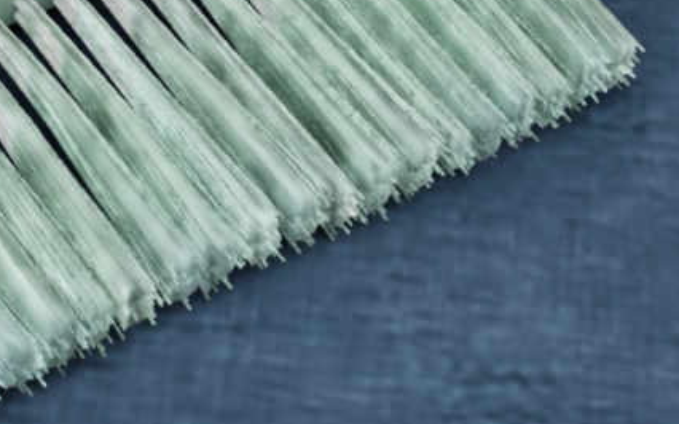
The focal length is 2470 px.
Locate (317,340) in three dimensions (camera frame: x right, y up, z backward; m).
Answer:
(-0.003, -0.018, -0.342)

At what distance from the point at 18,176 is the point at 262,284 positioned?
38mm

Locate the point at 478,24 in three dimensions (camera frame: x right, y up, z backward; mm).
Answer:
(21, 29, -377)

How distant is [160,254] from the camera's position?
0.34 meters

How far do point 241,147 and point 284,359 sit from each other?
0.03 metres

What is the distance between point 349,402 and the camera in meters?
0.34

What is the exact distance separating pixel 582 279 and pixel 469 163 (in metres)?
0.03

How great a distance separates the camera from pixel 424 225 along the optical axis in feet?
1.17

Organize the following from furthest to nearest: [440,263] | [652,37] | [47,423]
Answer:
[652,37] > [440,263] > [47,423]

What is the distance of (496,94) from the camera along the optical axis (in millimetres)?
366

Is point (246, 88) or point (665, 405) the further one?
point (246, 88)

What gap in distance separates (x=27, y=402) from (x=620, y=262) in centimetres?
8.7

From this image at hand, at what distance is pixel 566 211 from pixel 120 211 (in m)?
0.07

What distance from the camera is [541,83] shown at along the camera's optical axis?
36.7 cm

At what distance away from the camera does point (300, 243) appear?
0.35 metres

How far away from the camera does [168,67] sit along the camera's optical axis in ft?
1.20

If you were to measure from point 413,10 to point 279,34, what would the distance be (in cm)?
2.1

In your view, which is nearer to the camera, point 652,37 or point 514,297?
point 514,297

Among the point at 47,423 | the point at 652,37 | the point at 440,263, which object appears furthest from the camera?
the point at 652,37

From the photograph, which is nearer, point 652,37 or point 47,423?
point 47,423

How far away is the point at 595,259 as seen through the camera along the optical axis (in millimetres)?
355

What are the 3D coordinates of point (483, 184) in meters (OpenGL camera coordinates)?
(0.021, 0.004, -0.364)

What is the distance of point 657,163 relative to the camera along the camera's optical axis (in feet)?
1.21
